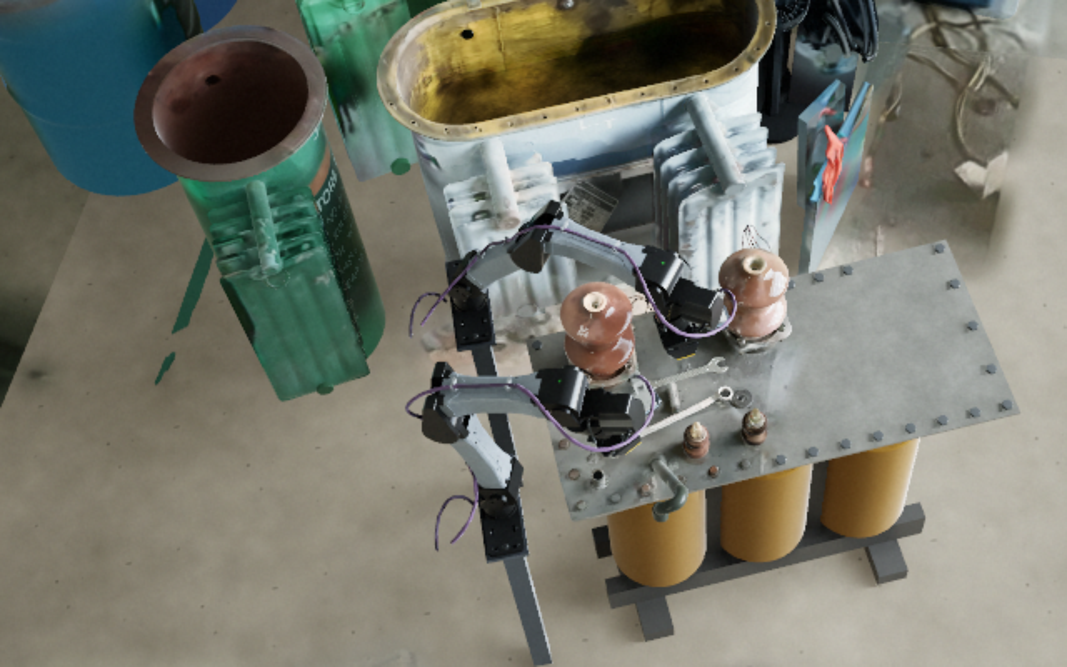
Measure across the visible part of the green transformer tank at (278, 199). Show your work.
Physical size ~ 88.1 cm
Edge pixels: (196, 35), (366, 374)
Apparent size = sqrt((366 - 196)**2 + (374 - 35)**2) = 379 px
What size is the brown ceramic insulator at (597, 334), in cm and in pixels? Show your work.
Physical size ~ 18.3 cm
Edge pixels: (592, 282), (602, 376)
Apparent size = sqrt((602 - 592)**2 + (376 - 282)**2) = 95 px
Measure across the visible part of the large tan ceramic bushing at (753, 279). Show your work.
Physical size ~ 17.9 cm
Edge pixels: (753, 246), (753, 338)
Apparent size = 338 - 246 = 92 px
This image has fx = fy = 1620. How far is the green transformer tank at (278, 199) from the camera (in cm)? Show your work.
Distance from the camera = focal length * physical size / apparent size = 1620 * 88.1 / 379 = 376.6 cm
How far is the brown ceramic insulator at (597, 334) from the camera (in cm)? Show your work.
Distance from the camera = focal length * physical size / apparent size = 1620 * 18.3 / 95 = 312.1 cm
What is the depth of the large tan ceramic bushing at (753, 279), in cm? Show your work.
Distance from the camera = focal length * physical size / apparent size = 1620 * 17.9 / 92 = 315.2 cm
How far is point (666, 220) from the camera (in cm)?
361.8
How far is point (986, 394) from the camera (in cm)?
306.8
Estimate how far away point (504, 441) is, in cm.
377.6
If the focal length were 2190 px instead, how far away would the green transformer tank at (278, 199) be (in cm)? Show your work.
Distance from the camera = focal length * physical size / apparent size = 2190 * 88.1 / 379 = 509.1 cm
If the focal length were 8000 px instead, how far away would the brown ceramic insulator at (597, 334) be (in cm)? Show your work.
Distance from the camera = focal length * physical size / apparent size = 8000 * 18.3 / 95 = 1541.1 cm
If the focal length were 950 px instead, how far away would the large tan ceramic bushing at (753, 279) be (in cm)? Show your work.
Distance from the camera = focal length * physical size / apparent size = 950 * 17.9 / 92 = 184.8 cm
